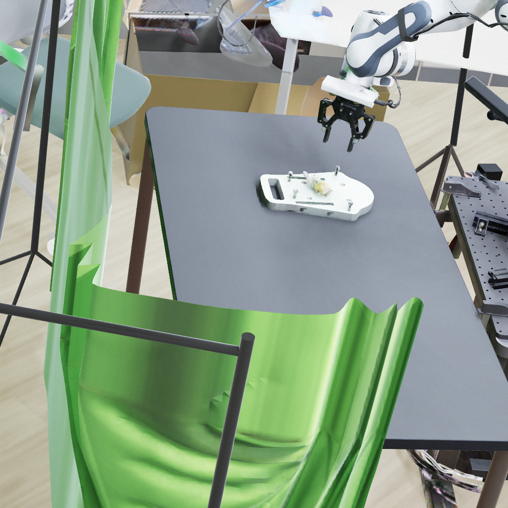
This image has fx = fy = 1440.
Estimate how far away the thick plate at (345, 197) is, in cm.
353.8
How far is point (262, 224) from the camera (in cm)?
341.2
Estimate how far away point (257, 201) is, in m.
3.494
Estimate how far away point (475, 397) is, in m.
3.004
